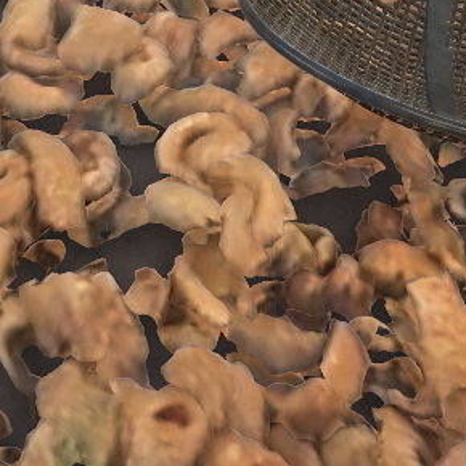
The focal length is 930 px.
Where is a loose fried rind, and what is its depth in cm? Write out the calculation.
Pixel: (211, 371)
Opposite edges: (178, 350), (228, 404)
Span in the image = sqrt((228 - 178)**2 + (404 - 350)**2) = 74 px
Physical span ~ 2.3 cm
Distance = focal length * physical span / span in the image = 930 * 2.3 / 74 = 28.9 cm
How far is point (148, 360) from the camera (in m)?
0.351
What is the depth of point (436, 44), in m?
0.420
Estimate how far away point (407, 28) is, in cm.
42.7
